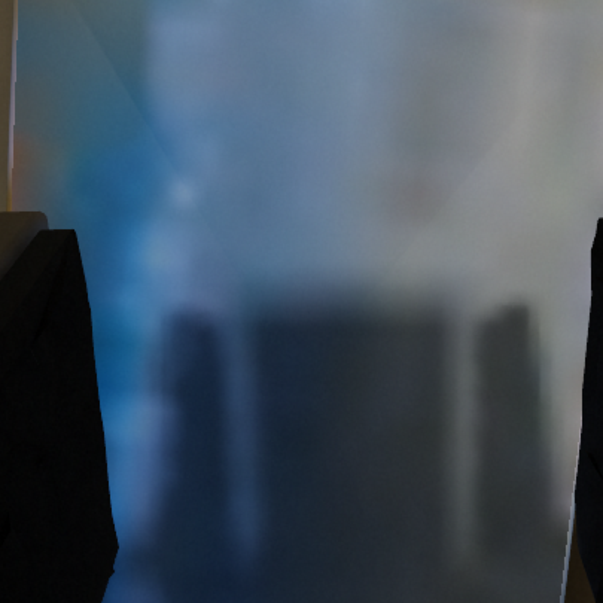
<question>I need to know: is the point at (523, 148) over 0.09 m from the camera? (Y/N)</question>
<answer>Y</answer>
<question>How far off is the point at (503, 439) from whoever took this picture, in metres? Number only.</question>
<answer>0.152</answer>
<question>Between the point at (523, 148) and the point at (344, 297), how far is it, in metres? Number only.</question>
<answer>0.029</answer>
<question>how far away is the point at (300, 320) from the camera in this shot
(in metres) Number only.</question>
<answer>0.152</answer>
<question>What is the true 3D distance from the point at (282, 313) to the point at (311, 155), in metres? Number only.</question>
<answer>0.020</answer>
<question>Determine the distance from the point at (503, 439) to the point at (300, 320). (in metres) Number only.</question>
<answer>0.030</answer>
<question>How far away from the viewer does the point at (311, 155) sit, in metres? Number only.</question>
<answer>0.150</answer>
